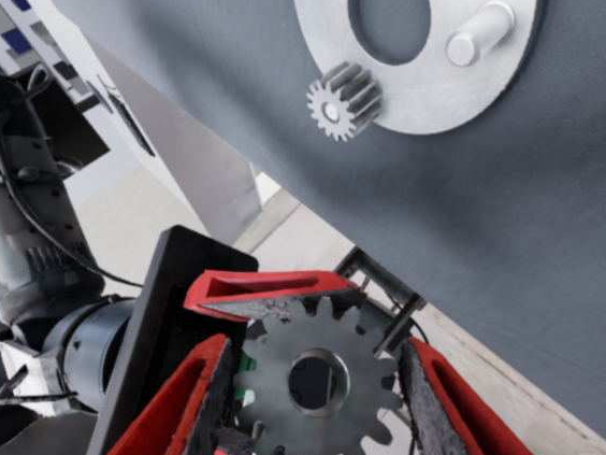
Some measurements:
what is distance of point (258, 297) to the camera
113 mm
Range to point (413, 431)?
77 mm
checking depth order, the silver gear near (270, 373) or point (371, 125) nearer the camera?
The silver gear near (270, 373)
If I'm looking through this camera, how far away is the silver carrier plate near (488, 17)?
127 mm
Is point (60, 439) or point (583, 344) the nearer one?
Point (583, 344)
Which is further into the scene, point (523, 216) or point (159, 359)?
Point (523, 216)
